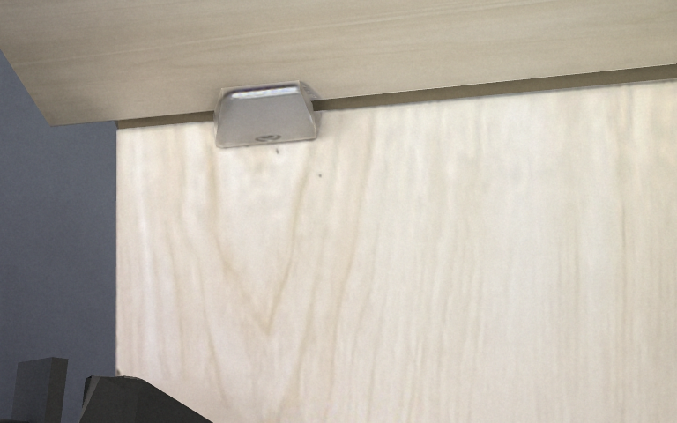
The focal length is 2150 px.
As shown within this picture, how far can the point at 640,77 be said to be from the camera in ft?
3.246

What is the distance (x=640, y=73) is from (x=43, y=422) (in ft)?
1.203

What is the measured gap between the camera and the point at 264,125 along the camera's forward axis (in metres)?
0.959

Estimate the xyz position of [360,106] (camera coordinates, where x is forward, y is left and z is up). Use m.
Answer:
(0.986, -0.010, 0.048)

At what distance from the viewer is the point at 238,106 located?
3.077 ft

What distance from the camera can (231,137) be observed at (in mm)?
967

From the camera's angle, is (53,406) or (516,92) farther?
(516,92)

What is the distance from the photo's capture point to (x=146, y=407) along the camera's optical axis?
0.765 meters

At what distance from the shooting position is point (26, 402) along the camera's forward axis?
788 millimetres

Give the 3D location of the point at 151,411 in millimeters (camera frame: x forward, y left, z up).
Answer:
(766, 67, -71)

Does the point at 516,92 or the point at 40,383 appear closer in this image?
the point at 40,383

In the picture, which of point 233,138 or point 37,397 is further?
point 233,138

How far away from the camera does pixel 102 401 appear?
760 millimetres

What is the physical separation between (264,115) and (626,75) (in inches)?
6.75

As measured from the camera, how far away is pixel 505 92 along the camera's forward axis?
0.988 meters

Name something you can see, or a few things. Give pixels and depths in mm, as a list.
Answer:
- silver partition clamp [235,119]: 950 mm

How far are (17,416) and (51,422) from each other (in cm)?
5.3

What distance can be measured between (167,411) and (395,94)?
26.5 centimetres
